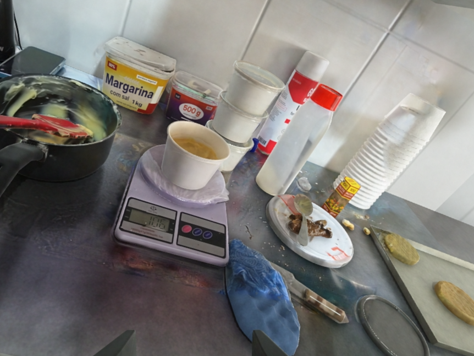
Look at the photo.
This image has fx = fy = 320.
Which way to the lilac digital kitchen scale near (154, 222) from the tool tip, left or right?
left
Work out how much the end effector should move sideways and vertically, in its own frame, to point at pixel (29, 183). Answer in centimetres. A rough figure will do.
left 23 centimetres and down 2 centimetres
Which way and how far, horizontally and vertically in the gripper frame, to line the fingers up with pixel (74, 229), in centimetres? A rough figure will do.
left 16 centimetres and down 7 centimetres
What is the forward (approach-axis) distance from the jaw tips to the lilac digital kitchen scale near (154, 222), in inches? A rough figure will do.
approx. 12 inches
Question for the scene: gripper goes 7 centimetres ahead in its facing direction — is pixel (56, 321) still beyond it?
yes
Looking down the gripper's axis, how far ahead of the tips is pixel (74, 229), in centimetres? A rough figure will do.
approx. 27 centimetres
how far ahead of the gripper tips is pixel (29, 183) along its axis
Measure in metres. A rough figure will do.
approx. 0.31 metres
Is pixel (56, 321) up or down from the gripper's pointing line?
down
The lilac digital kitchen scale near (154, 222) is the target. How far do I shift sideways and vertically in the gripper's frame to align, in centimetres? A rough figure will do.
left 7 centimetres and down 7 centimetres
